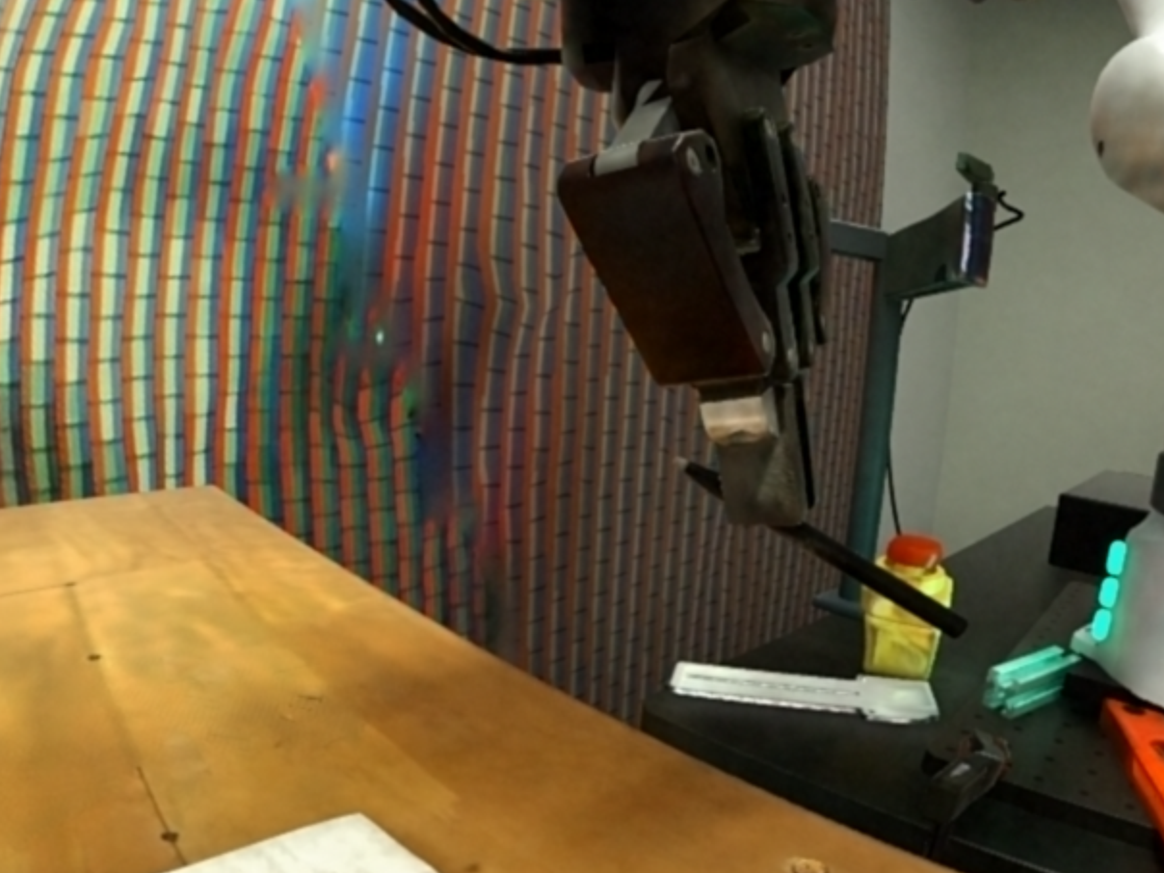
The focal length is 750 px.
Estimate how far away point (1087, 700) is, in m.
0.40
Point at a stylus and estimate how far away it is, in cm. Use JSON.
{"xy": [837, 550], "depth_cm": 20.2}
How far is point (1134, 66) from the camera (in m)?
0.30
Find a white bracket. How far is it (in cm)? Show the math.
Position in the image: (848, 694)
Opposite edges: (667, 679), (936, 704)
Apparent size = sqrt((936 - 667)^2 + (704 - 679)^2) = 270 px
Actual size: about 17.1 cm
Depth = focal length * actual size / apparent size = 750 * 17.1 / 270 = 47.5 cm
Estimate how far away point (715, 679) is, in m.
0.47
